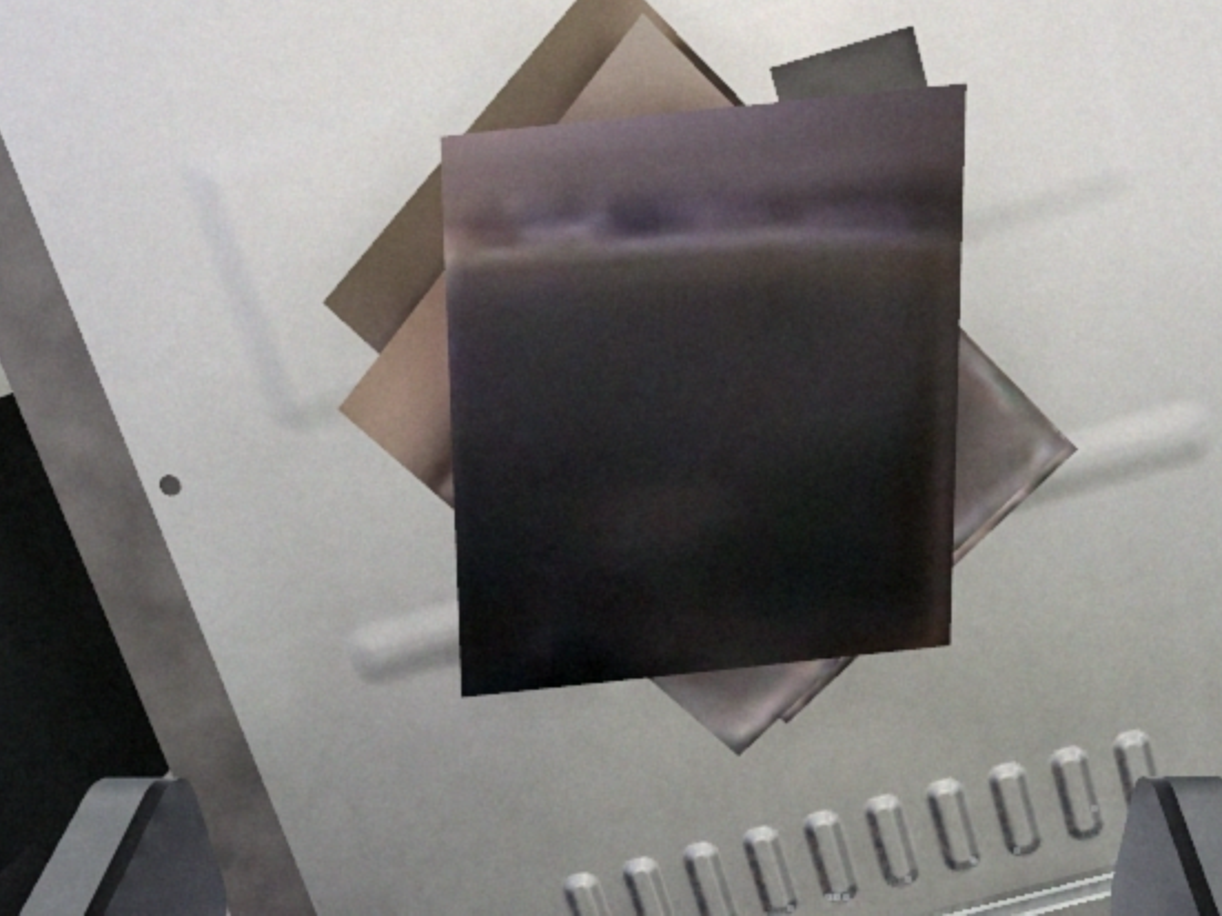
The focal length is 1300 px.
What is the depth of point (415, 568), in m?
0.269
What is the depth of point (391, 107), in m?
0.249
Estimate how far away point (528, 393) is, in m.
0.183
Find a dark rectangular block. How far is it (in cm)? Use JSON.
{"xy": [679, 491], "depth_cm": 18.6}
